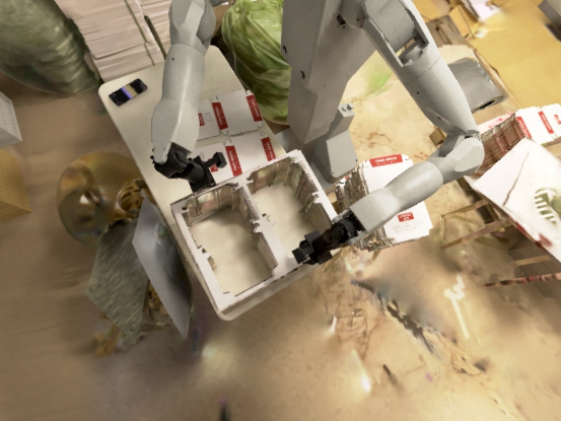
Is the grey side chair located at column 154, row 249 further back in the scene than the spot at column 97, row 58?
No.
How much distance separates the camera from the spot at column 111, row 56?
6.4 feet.
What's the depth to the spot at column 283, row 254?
3.3 feet.
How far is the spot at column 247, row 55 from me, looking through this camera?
5.4 feet.
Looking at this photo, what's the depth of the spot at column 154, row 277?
3.8 feet.
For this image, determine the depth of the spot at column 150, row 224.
3.8 feet.
